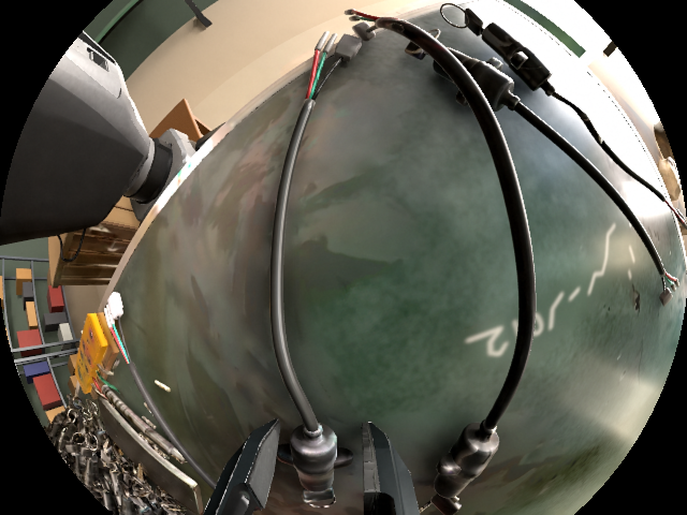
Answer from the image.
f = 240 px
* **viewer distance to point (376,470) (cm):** 6.5
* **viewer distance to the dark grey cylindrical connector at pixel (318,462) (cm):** 8.6
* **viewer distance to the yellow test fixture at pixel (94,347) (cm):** 12.5
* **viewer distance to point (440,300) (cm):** 10.7
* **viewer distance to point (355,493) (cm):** 10.6
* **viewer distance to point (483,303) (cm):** 10.4
